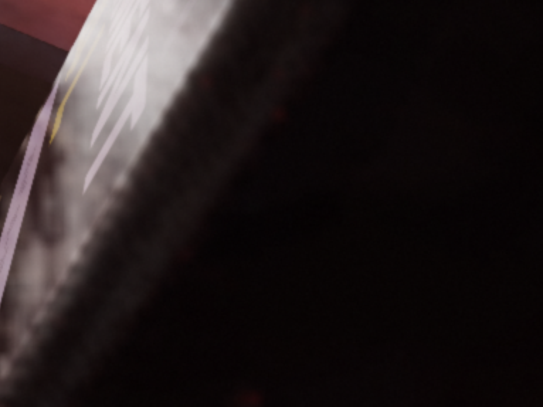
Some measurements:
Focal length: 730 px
Is the distance from the camera to the spot at [509, 373] smaller than the distance from the camera to the spot at [363, 176]? (yes/no) Answer: no
Give me the depth of the spot at [312, 48]. [centimetres] Tell me briefly. Answer: Somewhere near 7.9 cm.
How far is the spot at [387, 20] to the spot at [370, 192] (centimetres)? Answer in a sentence. Answer: It's about 2.2 cm.
Quick one: depth of the spot at [370, 192] (centimetres)? Tell me briefly. Answer: Estimated at 9.1 cm.
Let me check the distance from the spot at [247, 41] to the spot at [363, 176]. [centimetres] Answer in a sentence. Answer: I get 2.2 cm.
